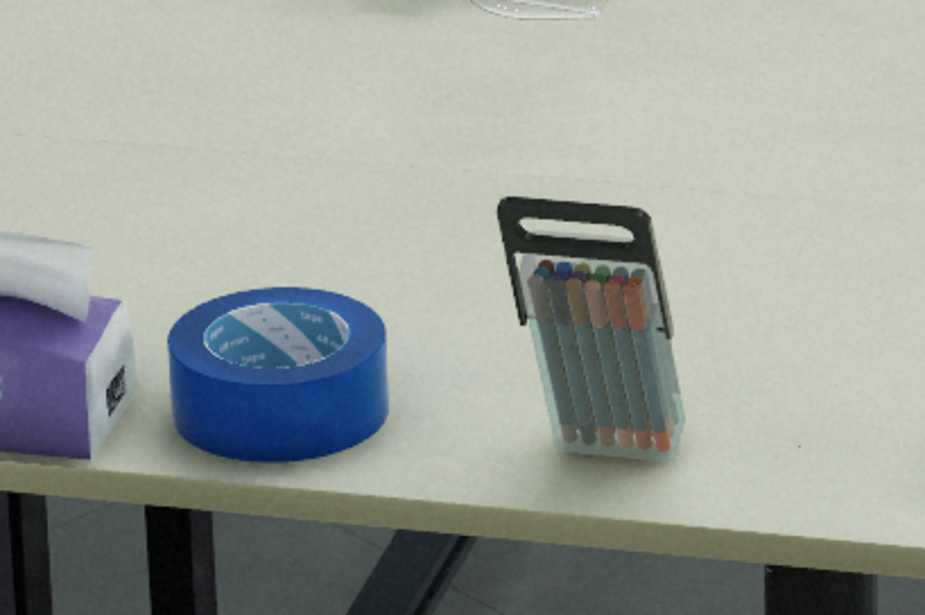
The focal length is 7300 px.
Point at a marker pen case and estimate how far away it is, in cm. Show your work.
Position in the image: (589, 414)
Edges: (534, 339), (671, 312)
Span in the image = √((671 − 534)² + (339 − 312)²) = 140 px
Physical span ≈ 7.8 cm
Distance from the camera = focal length × physical span ÷ span in the image = 7300 × 7.8 ÷ 140 = 406.7 cm
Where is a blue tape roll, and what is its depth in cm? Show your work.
Position in the image: (222, 353)
Edges: (169, 380), (386, 369)
Span in the image = √((386 − 169)² + (380 − 369)²) = 217 px
Physical span ≈ 11.8 cm
Distance from the camera = focal length × physical span ÷ span in the image = 7300 × 11.8 ÷ 217 = 397.0 cm
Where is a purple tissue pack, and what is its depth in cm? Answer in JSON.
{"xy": [35, 342], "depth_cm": 394.3}
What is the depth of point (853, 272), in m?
4.113
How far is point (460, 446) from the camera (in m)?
3.943
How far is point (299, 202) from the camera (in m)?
4.234
